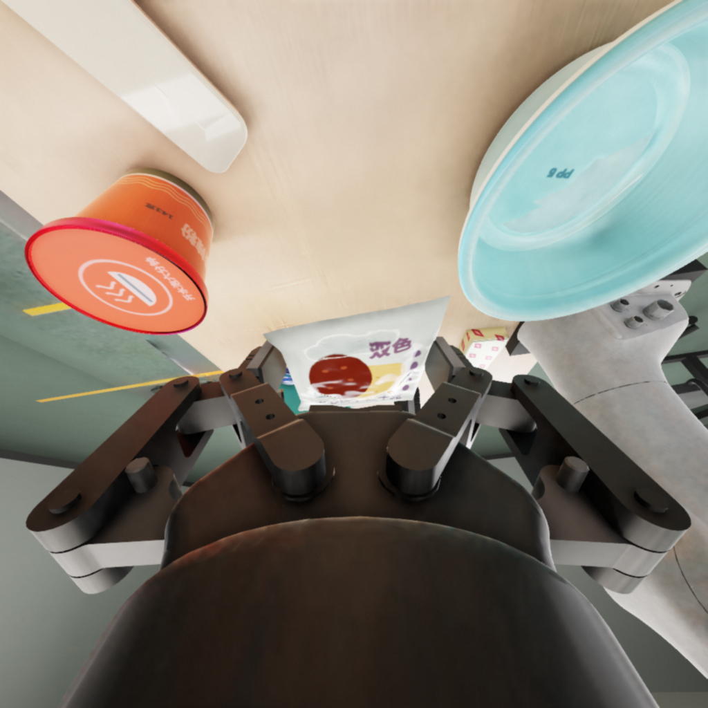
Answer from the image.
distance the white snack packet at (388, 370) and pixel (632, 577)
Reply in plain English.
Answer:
10.4 centimetres or so.
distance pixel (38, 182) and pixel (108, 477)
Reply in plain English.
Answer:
33.9 centimetres or so.
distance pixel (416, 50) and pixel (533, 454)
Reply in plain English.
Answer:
26.9 centimetres or so.
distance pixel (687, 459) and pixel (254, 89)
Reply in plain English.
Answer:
52.3 centimetres or so.
